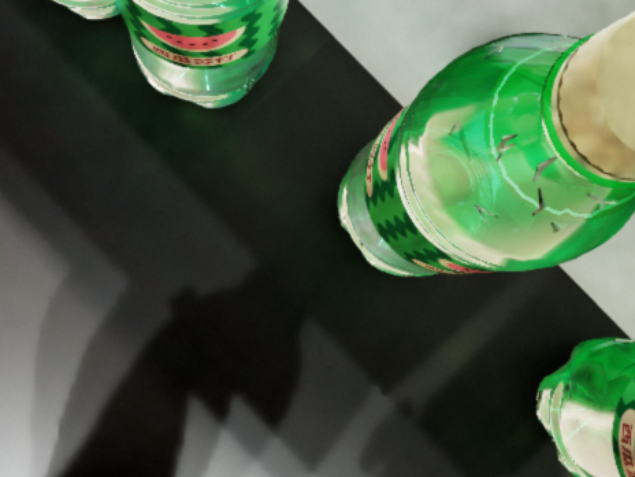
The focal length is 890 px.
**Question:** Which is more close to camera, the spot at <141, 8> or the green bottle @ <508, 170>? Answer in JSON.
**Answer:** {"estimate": "green bottle @ <508, 170>"}

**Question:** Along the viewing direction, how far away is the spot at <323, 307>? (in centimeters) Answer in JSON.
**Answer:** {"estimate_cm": 39.5}

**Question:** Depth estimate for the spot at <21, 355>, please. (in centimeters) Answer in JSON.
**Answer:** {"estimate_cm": 38.0}

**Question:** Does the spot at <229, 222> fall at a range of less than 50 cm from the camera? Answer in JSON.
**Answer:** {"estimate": true}

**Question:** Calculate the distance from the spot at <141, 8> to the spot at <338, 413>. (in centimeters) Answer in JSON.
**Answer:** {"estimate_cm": 20.6}

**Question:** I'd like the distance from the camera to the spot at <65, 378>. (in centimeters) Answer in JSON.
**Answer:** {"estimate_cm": 38.1}

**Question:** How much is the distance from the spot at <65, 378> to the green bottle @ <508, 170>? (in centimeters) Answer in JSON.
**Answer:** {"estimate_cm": 24.6}

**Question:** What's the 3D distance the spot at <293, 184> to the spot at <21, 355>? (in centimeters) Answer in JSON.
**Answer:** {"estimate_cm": 14.0}

